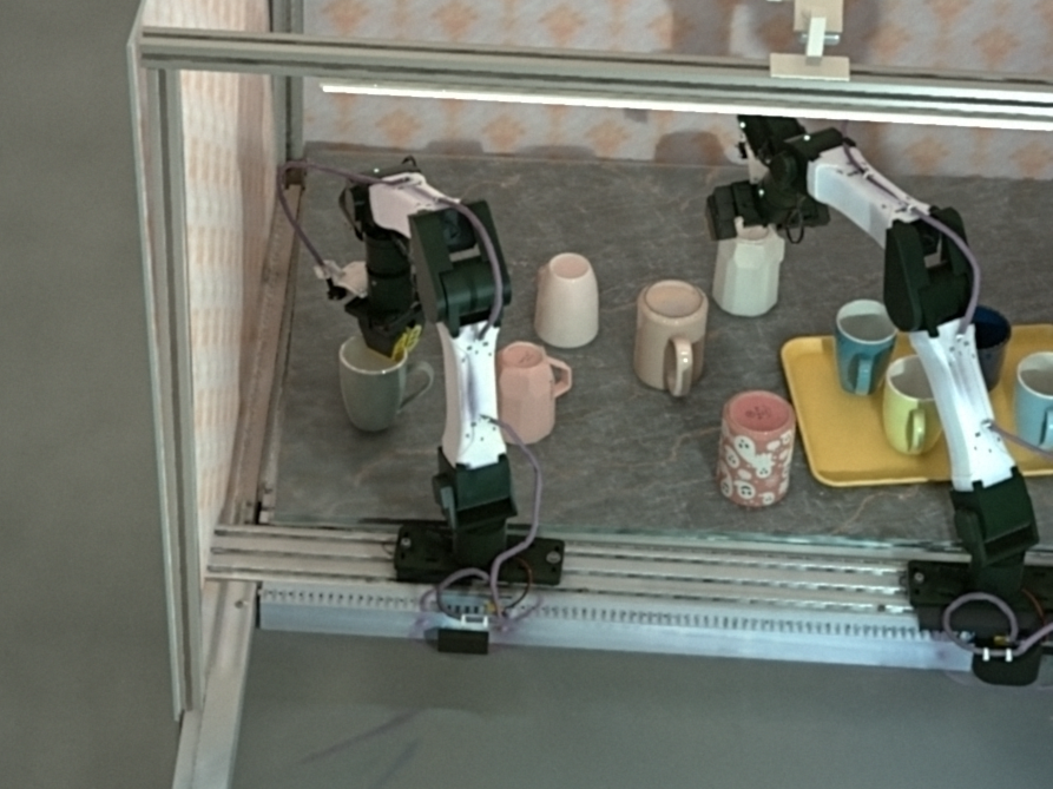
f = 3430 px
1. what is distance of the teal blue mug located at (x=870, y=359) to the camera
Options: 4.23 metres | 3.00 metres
4.23 metres
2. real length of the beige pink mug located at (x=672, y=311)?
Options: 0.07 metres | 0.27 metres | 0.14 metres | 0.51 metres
0.14 metres
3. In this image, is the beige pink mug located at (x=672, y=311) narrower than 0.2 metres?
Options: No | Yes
Yes
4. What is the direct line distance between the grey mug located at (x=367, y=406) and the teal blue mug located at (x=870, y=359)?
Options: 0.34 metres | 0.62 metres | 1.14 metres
0.62 metres
